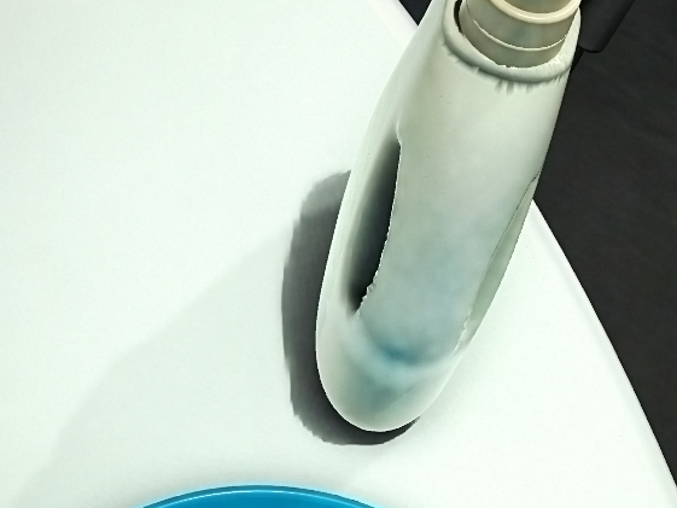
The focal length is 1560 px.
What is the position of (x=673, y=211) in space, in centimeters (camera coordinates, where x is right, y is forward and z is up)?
(36.2, 168.6, 4.6)

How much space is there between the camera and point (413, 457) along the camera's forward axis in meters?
0.28

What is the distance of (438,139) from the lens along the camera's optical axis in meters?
0.23

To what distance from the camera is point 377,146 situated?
0.26 meters

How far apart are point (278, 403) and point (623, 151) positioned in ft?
4.85

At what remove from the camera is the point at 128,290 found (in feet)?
0.96

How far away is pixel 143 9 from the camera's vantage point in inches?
13.03

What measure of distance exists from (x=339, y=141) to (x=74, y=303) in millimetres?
67

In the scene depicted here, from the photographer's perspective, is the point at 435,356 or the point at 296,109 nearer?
the point at 435,356

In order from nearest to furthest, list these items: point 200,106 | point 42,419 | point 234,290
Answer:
point 42,419 → point 234,290 → point 200,106

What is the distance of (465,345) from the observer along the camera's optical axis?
26.6cm

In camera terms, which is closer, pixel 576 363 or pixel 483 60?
pixel 483 60

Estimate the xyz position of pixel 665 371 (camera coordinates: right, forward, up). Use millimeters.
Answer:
(328, 1572, -117)

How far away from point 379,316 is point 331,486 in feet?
0.14

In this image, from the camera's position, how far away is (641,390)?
5.100ft

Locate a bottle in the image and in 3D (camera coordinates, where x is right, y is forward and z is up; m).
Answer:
(480, 182), at (0.021, 0.236, 0.011)

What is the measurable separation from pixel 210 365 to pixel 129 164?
4.7 centimetres

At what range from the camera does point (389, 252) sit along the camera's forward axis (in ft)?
0.81
